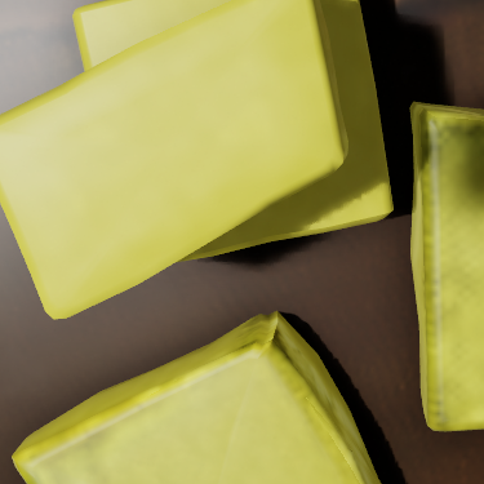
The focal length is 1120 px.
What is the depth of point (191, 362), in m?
0.16
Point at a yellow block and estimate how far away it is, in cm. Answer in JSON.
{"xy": [79, 199], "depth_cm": 11.1}
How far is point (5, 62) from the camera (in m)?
0.16
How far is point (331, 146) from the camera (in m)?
0.11
